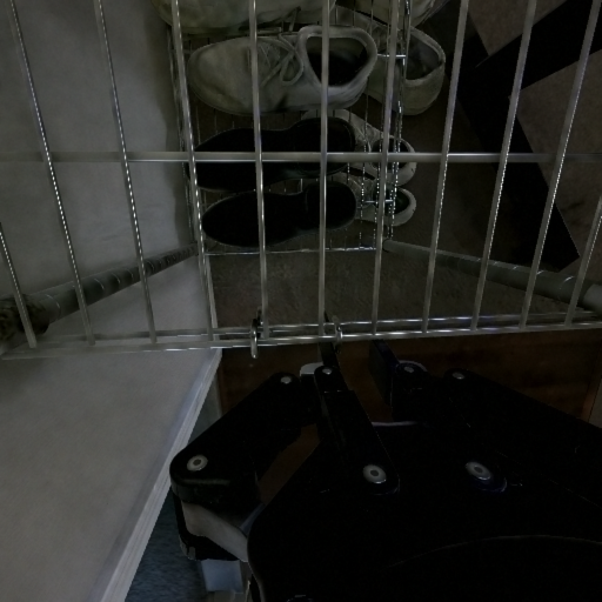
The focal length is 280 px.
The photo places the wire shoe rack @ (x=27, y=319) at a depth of 14.1cm.
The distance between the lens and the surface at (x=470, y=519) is 6.3cm.
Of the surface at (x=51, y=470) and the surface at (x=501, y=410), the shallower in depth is the surface at (x=501, y=410).
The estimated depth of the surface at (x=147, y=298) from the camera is 14.3cm.
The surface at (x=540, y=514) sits 6.4cm from the camera.
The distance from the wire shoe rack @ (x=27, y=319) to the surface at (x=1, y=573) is 17.5cm.
